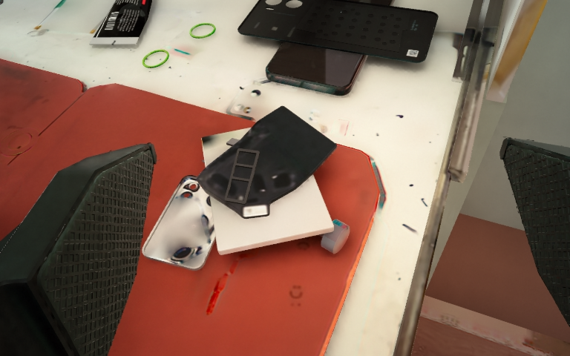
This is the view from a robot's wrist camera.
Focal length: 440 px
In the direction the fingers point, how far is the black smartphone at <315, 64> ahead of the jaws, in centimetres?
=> roughly 24.4 cm
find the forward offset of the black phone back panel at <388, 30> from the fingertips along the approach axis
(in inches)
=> roughly 11.1 in
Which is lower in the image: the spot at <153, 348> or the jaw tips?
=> the spot at <153, 348>
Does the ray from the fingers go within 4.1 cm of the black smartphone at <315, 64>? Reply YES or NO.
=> NO
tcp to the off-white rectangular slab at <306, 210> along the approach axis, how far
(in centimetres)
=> roughly 9.4 cm
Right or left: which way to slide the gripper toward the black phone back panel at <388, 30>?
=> right
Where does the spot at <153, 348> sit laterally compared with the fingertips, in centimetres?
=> left by 7.7 cm
